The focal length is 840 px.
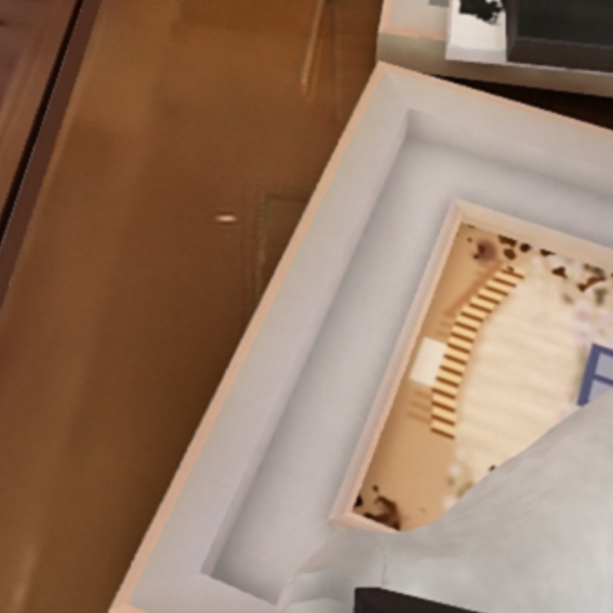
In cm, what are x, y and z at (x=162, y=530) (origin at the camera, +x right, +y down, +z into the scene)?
(-4.8, 7.5, 29.0)

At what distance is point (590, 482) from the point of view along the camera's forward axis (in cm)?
13.4

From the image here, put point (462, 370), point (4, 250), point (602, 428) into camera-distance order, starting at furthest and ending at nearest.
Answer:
point (4, 250) > point (462, 370) > point (602, 428)

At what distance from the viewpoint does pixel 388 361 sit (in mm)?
335

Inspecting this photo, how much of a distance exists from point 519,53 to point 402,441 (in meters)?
0.173

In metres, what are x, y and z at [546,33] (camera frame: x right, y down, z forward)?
(0.103, -0.117, 0.351)

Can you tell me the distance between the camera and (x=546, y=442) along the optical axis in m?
0.148

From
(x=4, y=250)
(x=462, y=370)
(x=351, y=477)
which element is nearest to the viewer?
(x=351, y=477)

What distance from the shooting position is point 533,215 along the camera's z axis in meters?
0.364

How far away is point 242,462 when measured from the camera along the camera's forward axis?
30.0 centimetres

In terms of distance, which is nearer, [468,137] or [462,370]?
[462,370]

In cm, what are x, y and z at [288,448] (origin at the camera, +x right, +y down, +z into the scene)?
(-0.7, 5.3, 32.0)

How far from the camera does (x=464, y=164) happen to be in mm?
377

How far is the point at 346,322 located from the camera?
0.343 m

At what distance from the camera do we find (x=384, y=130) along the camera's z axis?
1.195 feet

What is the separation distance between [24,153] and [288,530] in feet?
0.893

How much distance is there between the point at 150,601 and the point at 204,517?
3.1cm

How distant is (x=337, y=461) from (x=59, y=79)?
0.997 ft

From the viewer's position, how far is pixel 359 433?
1.057 feet

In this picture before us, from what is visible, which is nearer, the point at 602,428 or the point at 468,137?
the point at 602,428

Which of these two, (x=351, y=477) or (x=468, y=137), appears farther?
(x=468, y=137)

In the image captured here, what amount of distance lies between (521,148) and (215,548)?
0.685 feet
